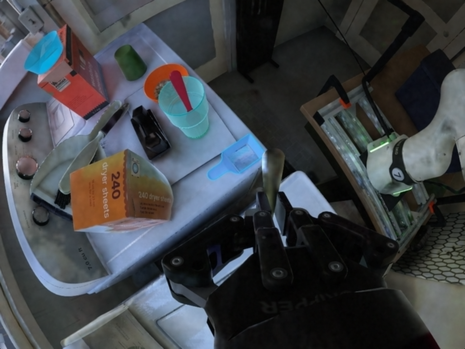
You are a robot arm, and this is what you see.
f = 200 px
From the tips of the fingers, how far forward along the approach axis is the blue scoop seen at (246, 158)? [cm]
about 28 centimetres
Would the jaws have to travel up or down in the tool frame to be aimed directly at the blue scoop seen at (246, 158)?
down
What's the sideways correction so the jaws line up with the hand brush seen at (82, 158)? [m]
left: 0.38 metres
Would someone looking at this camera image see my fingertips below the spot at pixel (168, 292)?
no
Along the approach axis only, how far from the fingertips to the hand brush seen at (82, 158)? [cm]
about 21 centimetres
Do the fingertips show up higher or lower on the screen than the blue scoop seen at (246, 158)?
lower
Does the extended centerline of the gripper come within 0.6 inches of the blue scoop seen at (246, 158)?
no
